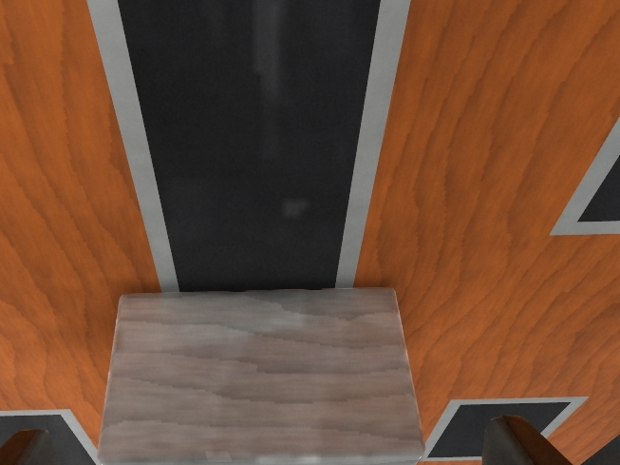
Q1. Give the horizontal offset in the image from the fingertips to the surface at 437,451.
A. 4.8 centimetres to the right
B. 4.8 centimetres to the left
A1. A. 4.8 centimetres to the right

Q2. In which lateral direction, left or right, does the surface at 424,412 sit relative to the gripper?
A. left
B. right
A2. B. right

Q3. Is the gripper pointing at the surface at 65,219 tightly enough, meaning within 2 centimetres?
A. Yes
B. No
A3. B. No

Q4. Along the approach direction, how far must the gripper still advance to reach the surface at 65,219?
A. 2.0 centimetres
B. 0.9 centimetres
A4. B. 0.9 centimetres

